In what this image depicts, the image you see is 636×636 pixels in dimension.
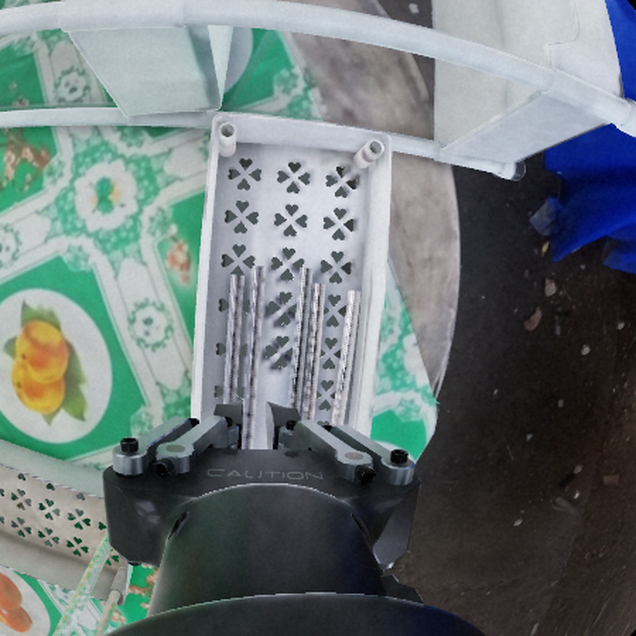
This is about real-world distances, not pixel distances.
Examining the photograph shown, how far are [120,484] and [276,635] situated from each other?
0.084 metres

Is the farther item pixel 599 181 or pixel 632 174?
pixel 599 181

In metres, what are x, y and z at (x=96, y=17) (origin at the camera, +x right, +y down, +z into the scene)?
(-0.086, -0.122, 0.129)

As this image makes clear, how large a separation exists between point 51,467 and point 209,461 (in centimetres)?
21.9

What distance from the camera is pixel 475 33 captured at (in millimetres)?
294

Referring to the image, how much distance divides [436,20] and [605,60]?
0.553 ft

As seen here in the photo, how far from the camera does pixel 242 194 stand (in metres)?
0.246

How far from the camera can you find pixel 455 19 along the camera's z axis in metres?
0.292

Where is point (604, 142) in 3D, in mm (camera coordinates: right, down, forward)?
(563, -327, 669)

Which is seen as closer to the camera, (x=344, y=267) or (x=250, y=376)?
(x=250, y=376)

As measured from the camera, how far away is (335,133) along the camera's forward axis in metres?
0.226

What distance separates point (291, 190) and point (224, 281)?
3.32 inches

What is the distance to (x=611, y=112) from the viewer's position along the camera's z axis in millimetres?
172

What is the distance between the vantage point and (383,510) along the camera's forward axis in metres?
0.107

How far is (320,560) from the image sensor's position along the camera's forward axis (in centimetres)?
6.3

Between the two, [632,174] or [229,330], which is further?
[632,174]

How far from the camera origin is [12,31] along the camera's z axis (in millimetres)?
126
